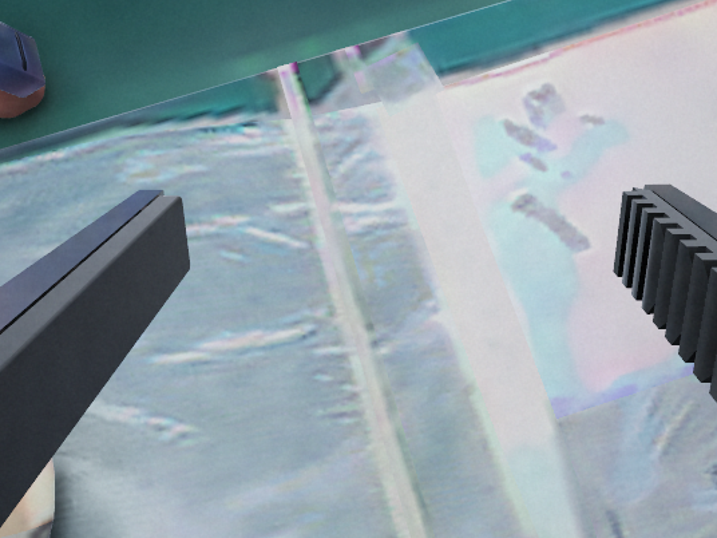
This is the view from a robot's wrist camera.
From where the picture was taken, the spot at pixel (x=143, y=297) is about 0.083m away.
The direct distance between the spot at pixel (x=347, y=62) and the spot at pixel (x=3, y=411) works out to 0.303m.
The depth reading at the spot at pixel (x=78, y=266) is 0.072m.
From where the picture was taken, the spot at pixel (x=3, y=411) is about 0.053m away.
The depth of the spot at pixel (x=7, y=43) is 0.310m.
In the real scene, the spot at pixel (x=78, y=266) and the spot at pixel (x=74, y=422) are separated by 0.017m, point to point.
